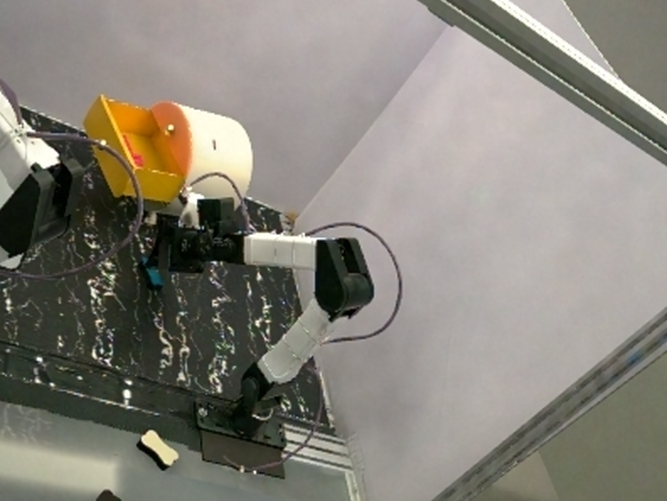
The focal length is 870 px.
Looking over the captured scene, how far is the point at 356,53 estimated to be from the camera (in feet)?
6.919

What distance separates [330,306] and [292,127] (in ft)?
2.814

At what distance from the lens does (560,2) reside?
65.45 inches

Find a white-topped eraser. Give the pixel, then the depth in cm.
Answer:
[150, 437], 151.4 cm

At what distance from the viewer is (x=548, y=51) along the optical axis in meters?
0.886

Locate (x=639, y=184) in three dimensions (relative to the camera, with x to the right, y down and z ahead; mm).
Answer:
(496, -107, 1410)

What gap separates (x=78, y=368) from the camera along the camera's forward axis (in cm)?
155.7

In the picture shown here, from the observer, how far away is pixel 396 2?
2.039 m

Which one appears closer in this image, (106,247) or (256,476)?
(256,476)

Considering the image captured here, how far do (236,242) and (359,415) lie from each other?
1.609 ft

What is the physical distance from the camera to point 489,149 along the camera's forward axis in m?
1.714

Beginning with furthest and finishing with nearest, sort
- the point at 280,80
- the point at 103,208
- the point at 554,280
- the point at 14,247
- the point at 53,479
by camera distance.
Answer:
1. the point at 280,80
2. the point at 103,208
3. the point at 554,280
4. the point at 53,479
5. the point at 14,247

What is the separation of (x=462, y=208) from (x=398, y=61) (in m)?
0.564

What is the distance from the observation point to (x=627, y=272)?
1.400 metres

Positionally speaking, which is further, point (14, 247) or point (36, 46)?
point (36, 46)

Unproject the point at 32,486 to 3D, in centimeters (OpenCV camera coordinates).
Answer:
(-46.2, 36.2, 133.2)

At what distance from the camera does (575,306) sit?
146.1cm

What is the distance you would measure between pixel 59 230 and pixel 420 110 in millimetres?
1029
